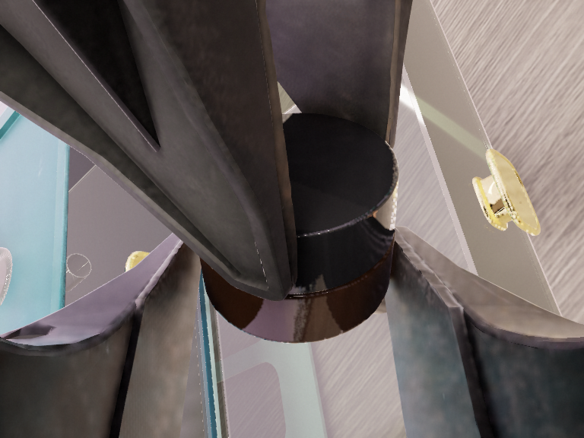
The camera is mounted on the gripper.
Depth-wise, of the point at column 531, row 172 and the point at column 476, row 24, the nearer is the point at column 531, row 172.
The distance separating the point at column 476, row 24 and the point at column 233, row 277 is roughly 27.9 cm.
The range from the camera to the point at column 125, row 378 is 8.6 cm.
